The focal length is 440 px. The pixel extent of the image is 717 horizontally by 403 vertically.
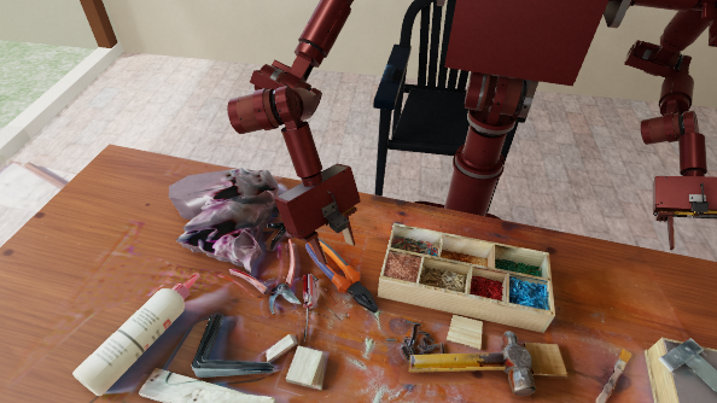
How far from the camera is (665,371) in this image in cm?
72.5

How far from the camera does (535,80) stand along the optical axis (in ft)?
3.214

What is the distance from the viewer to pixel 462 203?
4.302 feet

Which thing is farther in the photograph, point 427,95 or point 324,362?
point 427,95

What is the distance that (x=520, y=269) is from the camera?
0.887 meters

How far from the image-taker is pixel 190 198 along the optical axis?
93.5 centimetres

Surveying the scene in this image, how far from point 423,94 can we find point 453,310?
1.400 metres

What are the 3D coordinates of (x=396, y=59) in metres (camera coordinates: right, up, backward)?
(0.161, 0.601, -1.865)

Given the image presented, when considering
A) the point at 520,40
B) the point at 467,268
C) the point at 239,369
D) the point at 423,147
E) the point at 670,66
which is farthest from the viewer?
the point at 423,147

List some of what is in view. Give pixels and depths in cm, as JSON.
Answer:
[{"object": "chair", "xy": [435, 121], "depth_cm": 189.5}, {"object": "wooden compartment box", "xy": [391, 291], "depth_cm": 83.7}, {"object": "long wood board", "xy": [179, 389], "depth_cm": 71.7}, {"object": "hammer", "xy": [519, 384], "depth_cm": 71.6}, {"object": "white glue bottle", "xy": [149, 320], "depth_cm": 75.4}]

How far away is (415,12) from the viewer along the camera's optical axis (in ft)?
6.182

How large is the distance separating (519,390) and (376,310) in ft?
0.897

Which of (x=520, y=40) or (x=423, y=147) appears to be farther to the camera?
(x=423, y=147)

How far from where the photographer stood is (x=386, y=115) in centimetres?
168.8

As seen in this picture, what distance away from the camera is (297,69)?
97.2 cm

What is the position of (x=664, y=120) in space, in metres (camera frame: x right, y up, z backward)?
(0.686, 0.183, -0.982)

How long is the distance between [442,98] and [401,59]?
0.941 ft

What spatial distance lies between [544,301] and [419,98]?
54.39 inches
